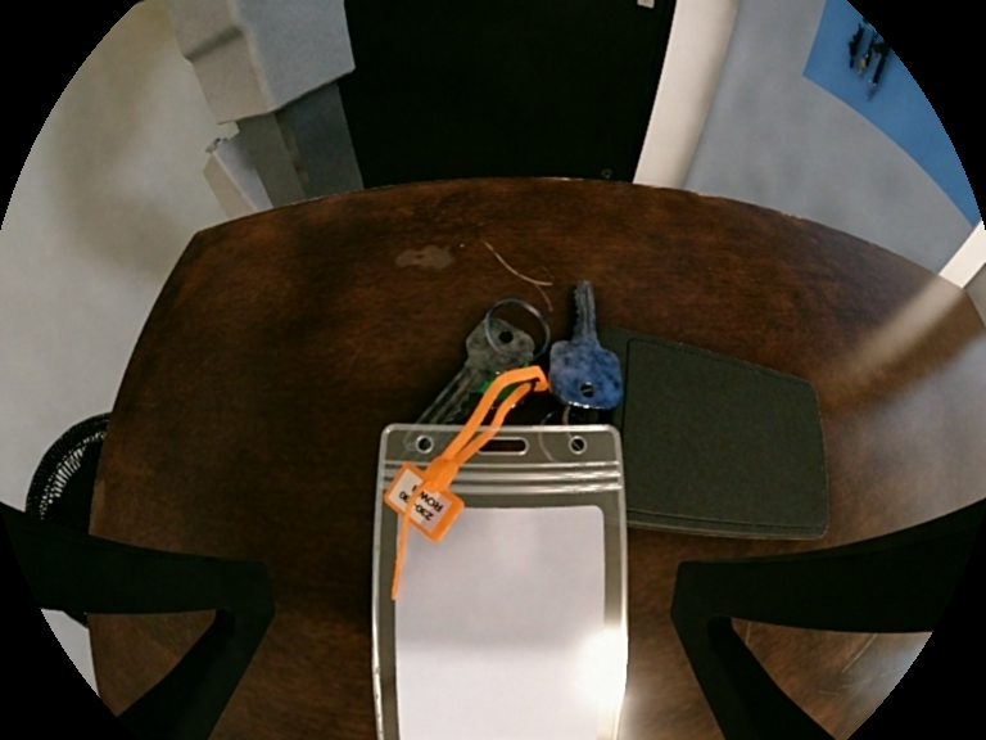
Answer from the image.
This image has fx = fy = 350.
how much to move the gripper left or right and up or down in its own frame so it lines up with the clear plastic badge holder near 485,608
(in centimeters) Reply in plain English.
The in-plane displacement from the gripper axis to the clear plastic badge holder near 485,608 amounts to 0.4 cm to the right and 1.0 cm down.
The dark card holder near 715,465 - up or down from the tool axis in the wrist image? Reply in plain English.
Up, toward the dark card holder near 715,465.
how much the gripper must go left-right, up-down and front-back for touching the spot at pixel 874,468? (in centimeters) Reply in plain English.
The move is 18.4 cm to the right, 0.5 cm up and 3.1 cm forward.
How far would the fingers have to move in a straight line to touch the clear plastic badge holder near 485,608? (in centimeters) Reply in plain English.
approx 2.1 cm
